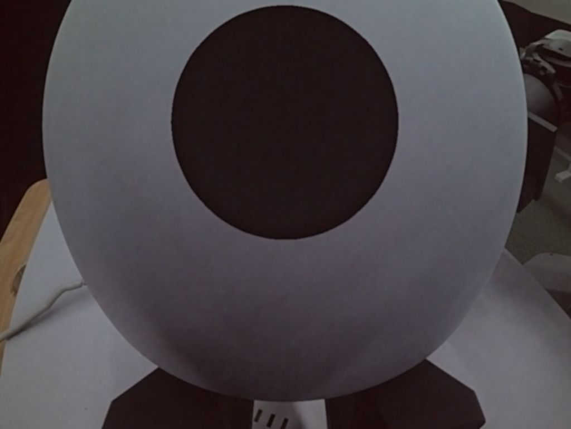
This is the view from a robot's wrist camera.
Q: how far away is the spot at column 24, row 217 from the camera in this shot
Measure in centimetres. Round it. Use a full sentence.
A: From the viewpoint of this photo, the spot at column 24, row 217 is 33 centimetres away.
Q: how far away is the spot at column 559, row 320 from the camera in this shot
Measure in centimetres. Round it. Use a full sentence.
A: From the viewpoint of this photo, the spot at column 559, row 320 is 18 centimetres away.
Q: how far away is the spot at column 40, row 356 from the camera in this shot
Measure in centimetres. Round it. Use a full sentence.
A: From the viewpoint of this photo, the spot at column 40, row 356 is 16 centimetres away.
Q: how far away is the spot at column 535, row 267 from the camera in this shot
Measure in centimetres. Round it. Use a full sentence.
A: From the viewpoint of this photo, the spot at column 535, row 267 is 50 centimetres away.
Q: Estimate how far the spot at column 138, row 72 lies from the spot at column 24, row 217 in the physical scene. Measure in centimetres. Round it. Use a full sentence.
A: The Euclidean distance from the spot at column 24, row 217 to the spot at column 138, row 72 measures 49 centimetres.
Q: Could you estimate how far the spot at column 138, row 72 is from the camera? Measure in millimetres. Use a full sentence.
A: From the lens, the spot at column 138, row 72 is about 15 millimetres away.
